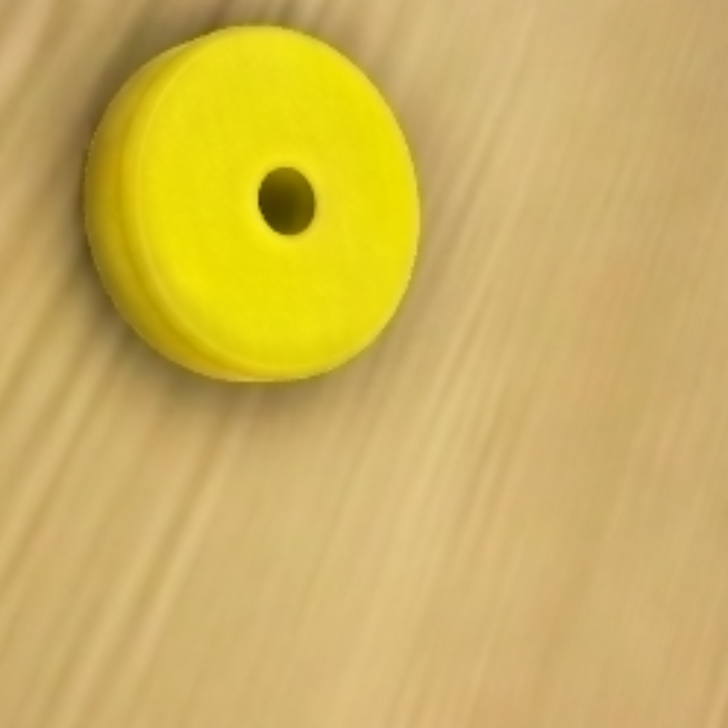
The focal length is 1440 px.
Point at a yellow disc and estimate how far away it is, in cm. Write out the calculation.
Location: (218, 250)
Edges: (252, 26), (252, 381)
Apparent size = 381 - 26 = 355 px
True size ≈ 3.7 cm
Distance = focal length · true size / apparent size = 1440 · 3.7 / 355 = 15.0 cm
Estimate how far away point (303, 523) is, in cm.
16.3
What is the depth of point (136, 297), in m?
0.143
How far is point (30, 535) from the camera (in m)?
0.142
